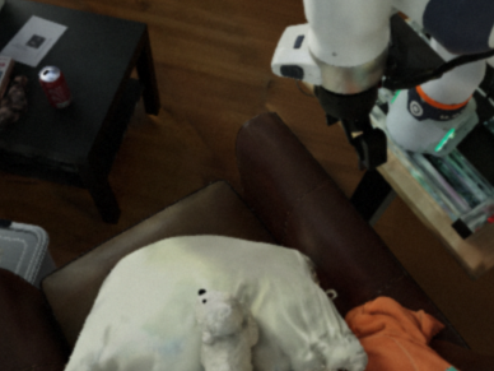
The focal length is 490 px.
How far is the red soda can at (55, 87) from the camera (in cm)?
138.1
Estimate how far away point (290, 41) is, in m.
0.574
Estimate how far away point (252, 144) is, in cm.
120.7
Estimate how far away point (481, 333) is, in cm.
167.6
